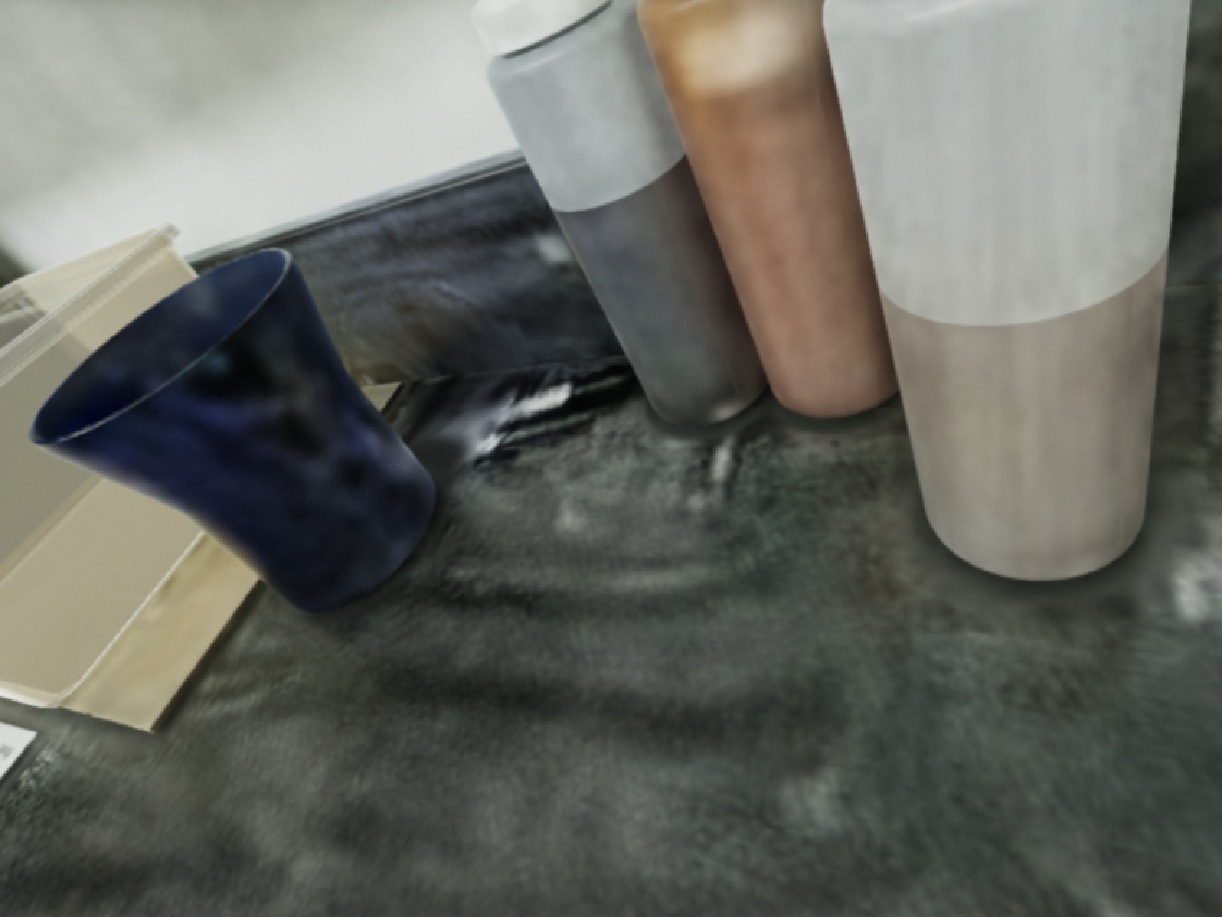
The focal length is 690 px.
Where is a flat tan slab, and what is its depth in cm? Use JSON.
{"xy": [156, 682], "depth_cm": 27.5}
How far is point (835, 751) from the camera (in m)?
0.160
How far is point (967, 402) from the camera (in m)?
0.136
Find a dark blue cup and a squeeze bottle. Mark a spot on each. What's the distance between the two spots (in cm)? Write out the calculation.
Dark blue cup: pixel (288, 426), depth ≈ 22.4 cm
Squeeze bottle: pixel (970, 244), depth ≈ 11.2 cm
Gap across the image ≈ 16.6 cm
Depth gap = 22.4 - 11.2 = 11.2 cm
Total distance = sqrt(gap across the image^2 + depth gap^2) = sqrt(16.6^2 + 11.2^2) = 20.0 cm
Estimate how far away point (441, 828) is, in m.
0.186
